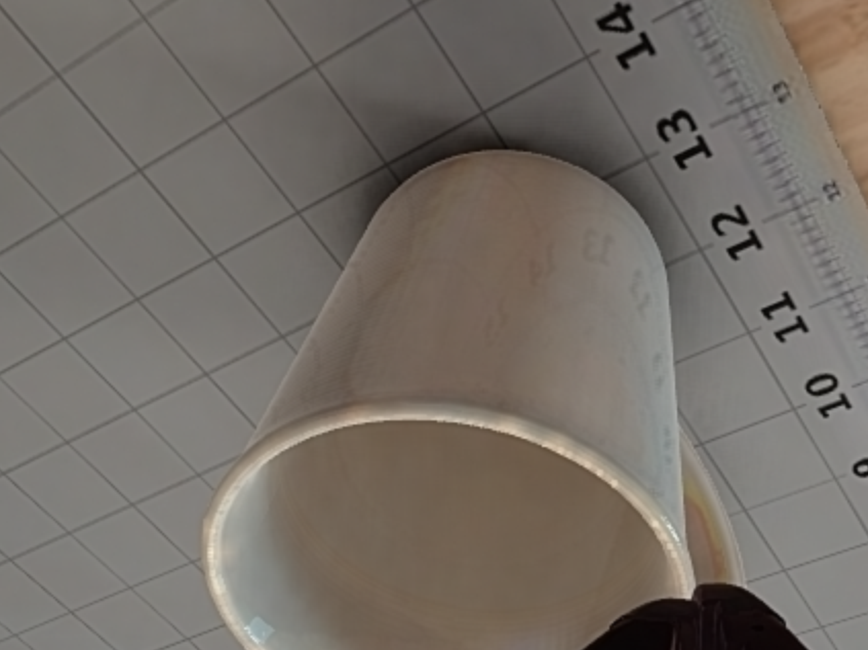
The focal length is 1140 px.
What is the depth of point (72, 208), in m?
0.263
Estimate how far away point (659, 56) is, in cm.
22.9
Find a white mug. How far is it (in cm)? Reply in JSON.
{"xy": [495, 486], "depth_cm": 25.5}
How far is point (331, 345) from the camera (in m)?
0.187
